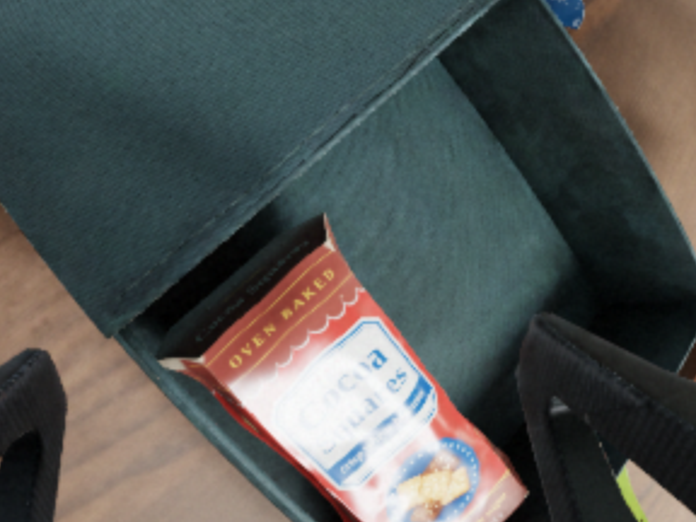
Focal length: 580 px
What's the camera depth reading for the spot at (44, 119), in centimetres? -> Maybe 14.7 cm.
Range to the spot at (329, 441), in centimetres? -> Somewhere near 18.6 cm.
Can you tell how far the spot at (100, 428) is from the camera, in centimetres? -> Roughly 19.9 cm from the viewpoint.
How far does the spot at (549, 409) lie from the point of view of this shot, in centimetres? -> Looks like 9.5 cm.
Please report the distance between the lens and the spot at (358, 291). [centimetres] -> Roughly 18.9 cm from the viewpoint.
